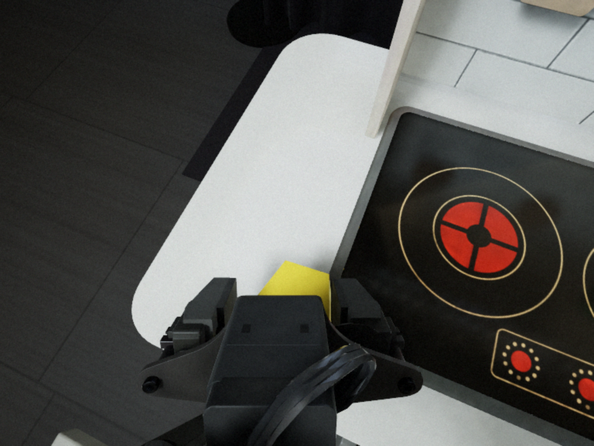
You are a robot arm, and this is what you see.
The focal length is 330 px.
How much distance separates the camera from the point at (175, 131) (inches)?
37.4 in
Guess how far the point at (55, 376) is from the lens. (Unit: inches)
27.5 in
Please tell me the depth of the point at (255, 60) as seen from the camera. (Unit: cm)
104.8 cm
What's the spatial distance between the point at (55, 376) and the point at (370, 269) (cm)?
79.8 cm
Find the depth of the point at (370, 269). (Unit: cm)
21.4 cm
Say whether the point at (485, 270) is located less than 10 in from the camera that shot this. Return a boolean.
true
